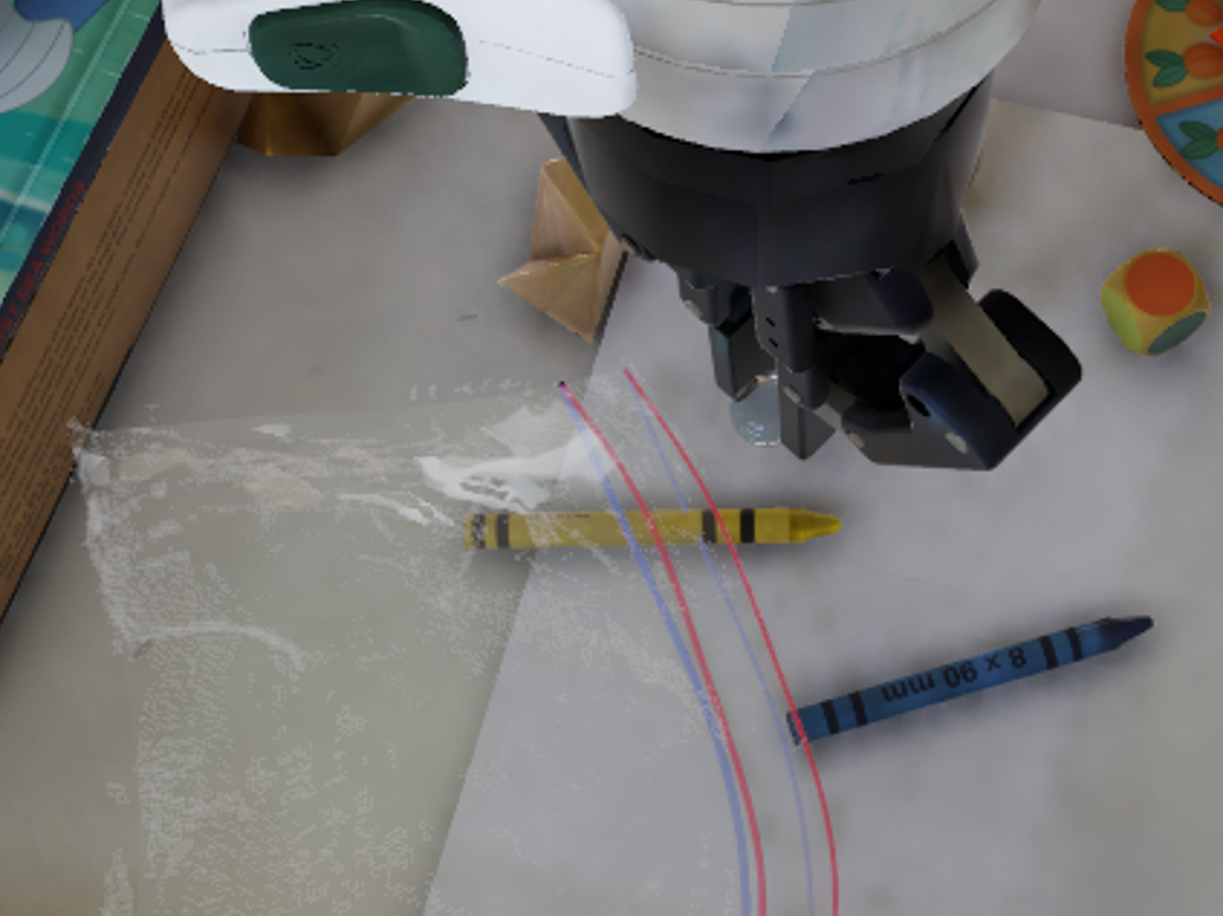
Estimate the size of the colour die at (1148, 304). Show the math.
Real size ≈ 2.5 cm
Edges: (1113, 328), (1196, 273)
Size in the image = √((1196 − 1113)² + (328 − 273)²) = 100 px
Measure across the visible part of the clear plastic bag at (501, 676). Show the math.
Real size ≈ 13.1 cm
Edges: (127, 698), (777, 660)
Size in the image = √((777 − 127)² + (698 − 660)²) = 651 px
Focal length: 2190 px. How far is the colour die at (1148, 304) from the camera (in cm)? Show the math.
Distance from the camera = focal length × real size ÷ size in the image = 2190 × 2.5 ÷ 100 = 54.8 cm
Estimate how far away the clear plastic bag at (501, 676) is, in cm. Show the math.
Distance from the camera = focal length × real size ÷ size in the image = 2190 × 13.1 ÷ 651 = 44.1 cm
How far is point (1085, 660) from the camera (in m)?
0.499
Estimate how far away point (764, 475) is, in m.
0.514
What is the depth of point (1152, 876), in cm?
48.1
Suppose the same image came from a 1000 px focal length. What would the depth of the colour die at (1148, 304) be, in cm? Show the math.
Distance from the camera = focal length × real size ÷ size in the image = 1000 × 2.5 ÷ 100 = 25.0 cm
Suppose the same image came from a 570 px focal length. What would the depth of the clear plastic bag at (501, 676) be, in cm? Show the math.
Distance from the camera = focal length × real size ÷ size in the image = 570 × 13.1 ÷ 651 = 11.5 cm
